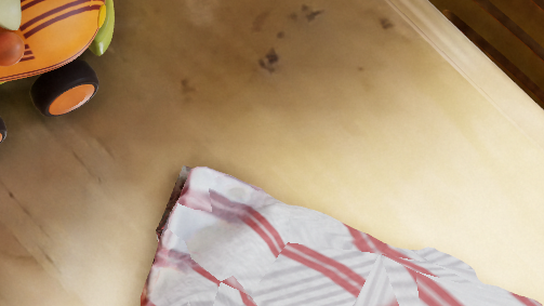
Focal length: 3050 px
Operator: Is the surface at (470, 281) or the surface at (435, 4) the nearer one? Answer in JSON.
Robot: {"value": "surface at (470, 281)"}
Operator: How do the surface at (486, 22) and the surface at (240, 211) compare, which is closer to the camera? Answer in JSON.
Robot: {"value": "surface at (240, 211)"}
Operator: I'd like the distance from the camera to the surface at (48, 12). [feet] Answer in JSON.
Robot: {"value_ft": 3.9}
Operator: What's the depth to the surface at (158, 280) in feet? Answer in JSON.
Robot: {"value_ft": 3.9}
Operator: Estimate the distance from the camera to the surface at (106, 11). [feet] Answer in JSON.
Robot: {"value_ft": 4.0}
Operator: Estimate the true distance between the surface at (470, 281) and the surface at (158, 280). [feet] Answer in JSON.
Robot: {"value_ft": 0.4}
